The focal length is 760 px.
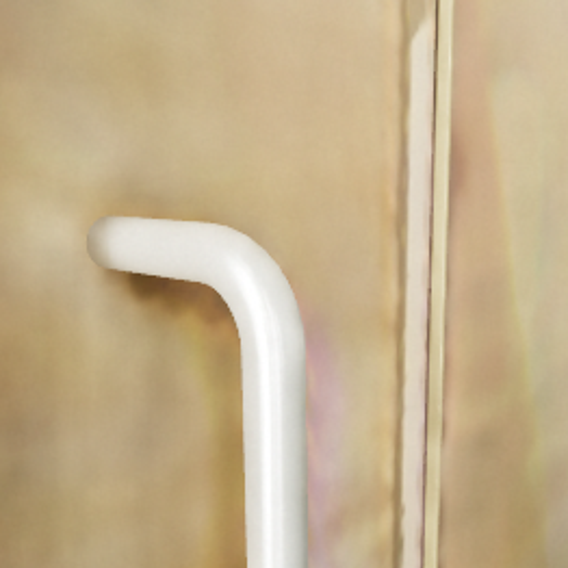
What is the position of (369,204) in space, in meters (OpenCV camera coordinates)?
(0.018, -0.017, 0.164)

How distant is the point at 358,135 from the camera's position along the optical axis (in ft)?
0.520

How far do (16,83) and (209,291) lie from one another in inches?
1.87

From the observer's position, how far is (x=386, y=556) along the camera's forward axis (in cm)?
18.5

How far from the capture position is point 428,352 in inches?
7.58

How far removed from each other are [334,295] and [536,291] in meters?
0.099

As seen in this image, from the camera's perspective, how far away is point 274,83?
137mm

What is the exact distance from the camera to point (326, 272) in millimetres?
155

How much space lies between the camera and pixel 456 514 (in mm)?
207

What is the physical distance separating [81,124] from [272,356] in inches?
1.79

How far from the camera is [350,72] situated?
0.505ft

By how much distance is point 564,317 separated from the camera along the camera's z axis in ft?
0.826

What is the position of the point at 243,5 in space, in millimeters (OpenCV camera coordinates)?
(-7, -48, 129)

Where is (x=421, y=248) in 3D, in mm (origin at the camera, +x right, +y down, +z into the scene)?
(33, -9, 182)

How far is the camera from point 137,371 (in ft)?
0.394
